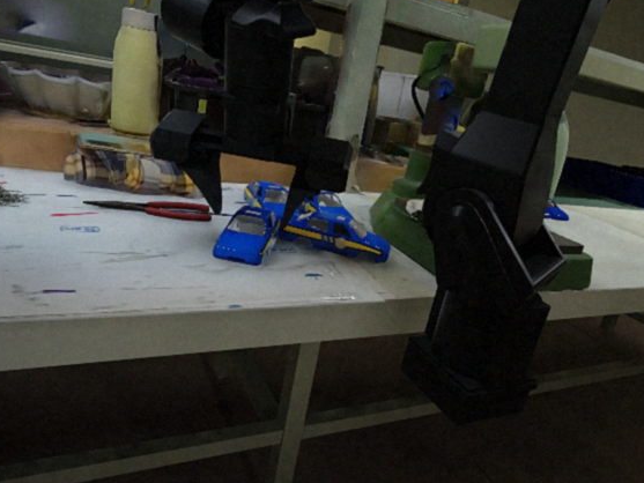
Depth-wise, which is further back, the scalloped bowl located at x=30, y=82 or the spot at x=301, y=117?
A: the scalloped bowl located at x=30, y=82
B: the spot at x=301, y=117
B: the spot at x=301, y=117
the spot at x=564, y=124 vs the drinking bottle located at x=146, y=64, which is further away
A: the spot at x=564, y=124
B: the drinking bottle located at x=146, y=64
A: the spot at x=564, y=124
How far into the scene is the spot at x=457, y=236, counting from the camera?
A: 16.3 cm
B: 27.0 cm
B: 27.0 cm
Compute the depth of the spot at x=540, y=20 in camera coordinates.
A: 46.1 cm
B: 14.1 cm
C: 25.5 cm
C: 25.5 cm
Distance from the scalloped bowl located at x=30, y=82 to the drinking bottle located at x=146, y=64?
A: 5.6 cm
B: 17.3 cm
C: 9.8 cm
B: 17.3 cm
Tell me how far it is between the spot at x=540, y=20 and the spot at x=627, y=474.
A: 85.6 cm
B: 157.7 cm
B: 157.7 cm
